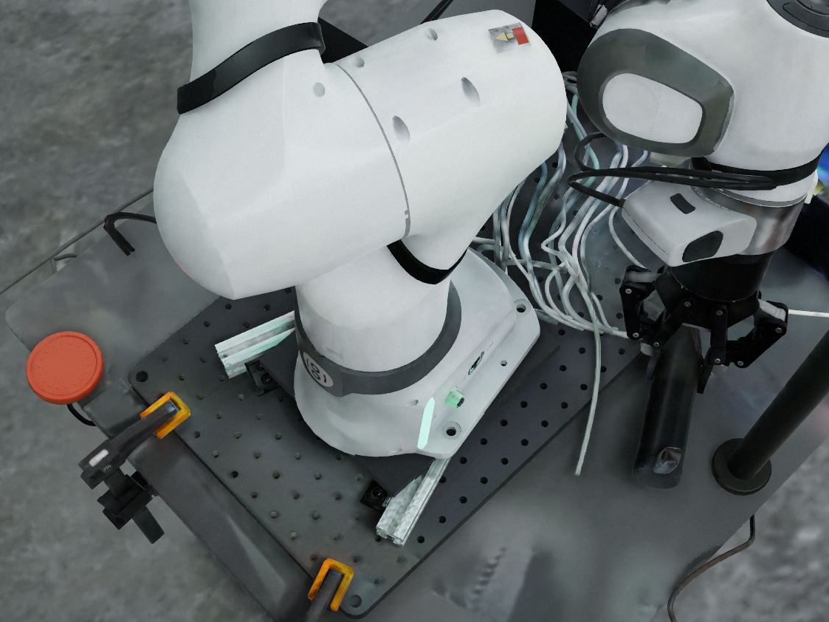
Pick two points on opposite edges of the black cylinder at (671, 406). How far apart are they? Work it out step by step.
Real span ≈ 3.9 cm
Opposite edges: (647, 402), (693, 411)
Apparent span = √((693 − 647)² + (411 − 402)²) = 47 px
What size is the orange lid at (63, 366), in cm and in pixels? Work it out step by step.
Real span ≈ 6.9 cm
Opposite edges: (29, 384), (99, 349)
Apparent span = √((99 − 29)² + (384 − 349)²) = 78 px
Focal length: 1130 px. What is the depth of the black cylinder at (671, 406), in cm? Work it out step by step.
Depth = focal length × real span ÷ apparent span = 1130 × 3.9 ÷ 47 = 93.8 cm
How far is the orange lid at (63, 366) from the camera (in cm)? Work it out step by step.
Depth = focal length × real span ÷ apparent span = 1130 × 6.9 ÷ 78 = 100.0 cm
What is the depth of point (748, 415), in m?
1.019
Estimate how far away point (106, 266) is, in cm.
107.4
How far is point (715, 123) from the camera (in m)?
0.762
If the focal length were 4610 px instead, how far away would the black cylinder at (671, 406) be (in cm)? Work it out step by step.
Depth = focal length × real span ÷ apparent span = 4610 × 3.9 ÷ 47 = 382.5 cm
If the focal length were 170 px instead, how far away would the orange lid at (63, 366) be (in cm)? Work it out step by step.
Depth = focal length × real span ÷ apparent span = 170 × 6.9 ÷ 78 = 15.0 cm
